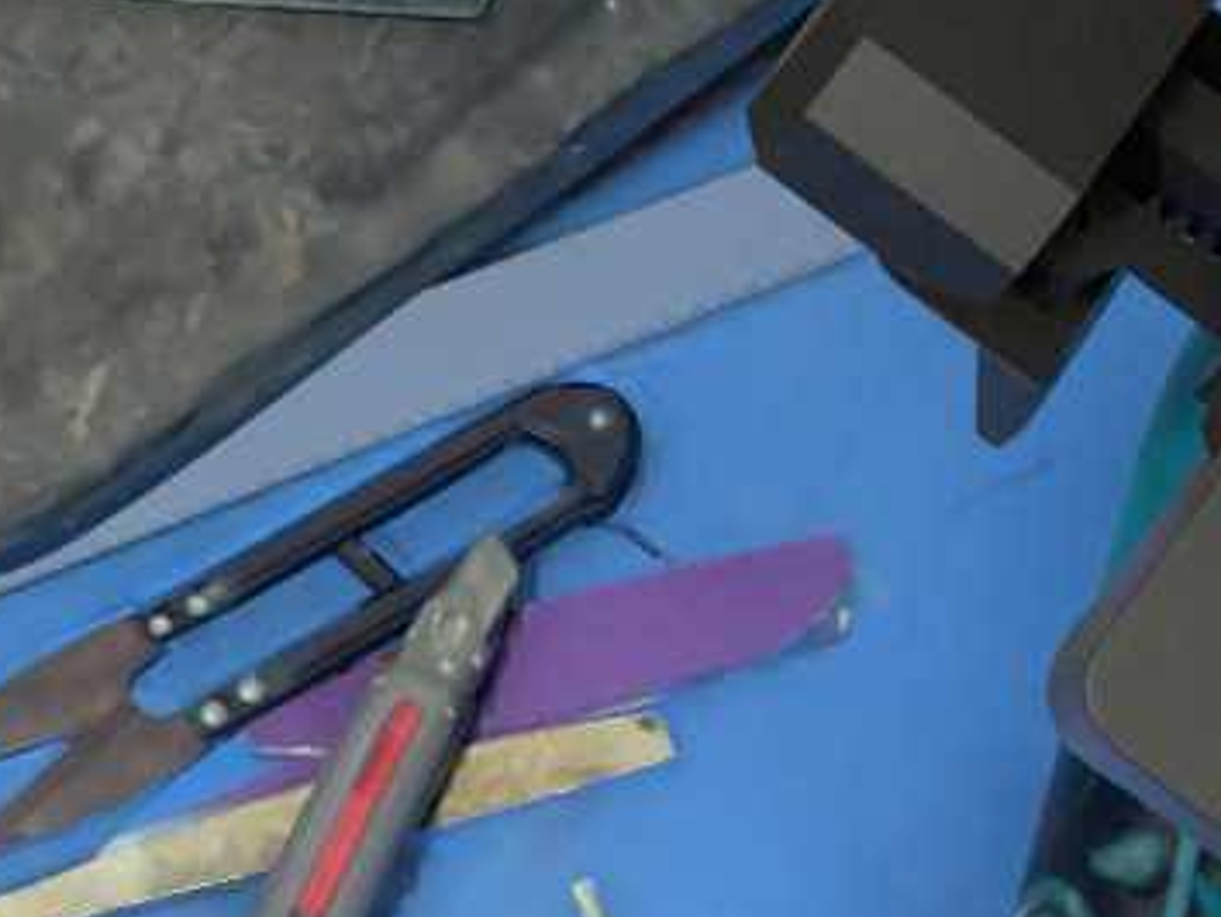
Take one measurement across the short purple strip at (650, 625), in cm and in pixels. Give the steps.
Physical size ≈ 1.9 cm
Endpoints: (637, 576), (670, 696)
Size in the image = √((670 − 637)² + (696 − 576)²) = 124 px
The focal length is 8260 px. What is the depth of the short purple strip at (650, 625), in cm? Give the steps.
Distance from the camera = focal length × physical size ÷ size in the image = 8260 × 1.9 ÷ 124 = 126.6 cm
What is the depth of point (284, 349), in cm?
117.7
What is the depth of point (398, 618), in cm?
118.3
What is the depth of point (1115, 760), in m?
0.991
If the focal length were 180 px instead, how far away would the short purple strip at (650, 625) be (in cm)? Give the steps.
Distance from the camera = focal length × physical size ÷ size in the image = 180 × 1.9 ÷ 124 = 2.8 cm
